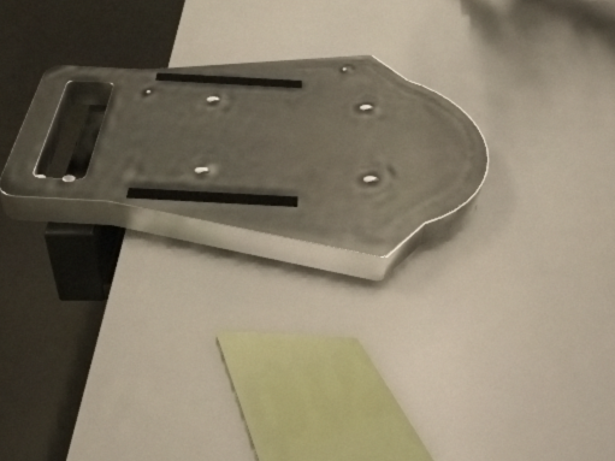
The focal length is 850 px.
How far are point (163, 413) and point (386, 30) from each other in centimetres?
36.9

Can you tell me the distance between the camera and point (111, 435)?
383mm

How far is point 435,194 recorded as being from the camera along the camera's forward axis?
48.6cm

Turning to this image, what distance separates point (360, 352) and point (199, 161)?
0.153 m

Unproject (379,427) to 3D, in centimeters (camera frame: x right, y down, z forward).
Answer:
(3.3, 9.1, 39.2)

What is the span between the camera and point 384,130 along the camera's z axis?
0.526m

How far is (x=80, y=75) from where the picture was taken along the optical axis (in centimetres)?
55.0

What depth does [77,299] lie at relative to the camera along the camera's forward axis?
51.3 centimetres

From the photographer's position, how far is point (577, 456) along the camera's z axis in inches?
15.37

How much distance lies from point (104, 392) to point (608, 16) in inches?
19.77

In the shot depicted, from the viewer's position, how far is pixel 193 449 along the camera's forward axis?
38.0 cm

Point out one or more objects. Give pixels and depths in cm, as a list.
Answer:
- grey metal plate (408,176): 49.6 cm
- sticky note (305,418): 39.3 cm

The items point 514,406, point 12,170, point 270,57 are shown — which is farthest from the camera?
point 270,57

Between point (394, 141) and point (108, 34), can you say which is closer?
point (394, 141)

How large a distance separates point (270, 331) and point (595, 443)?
16.3 cm

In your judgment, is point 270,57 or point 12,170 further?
point 270,57

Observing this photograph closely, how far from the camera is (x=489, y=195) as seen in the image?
517mm

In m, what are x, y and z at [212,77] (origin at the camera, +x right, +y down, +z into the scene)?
(-0.062, -0.100, 0.556)
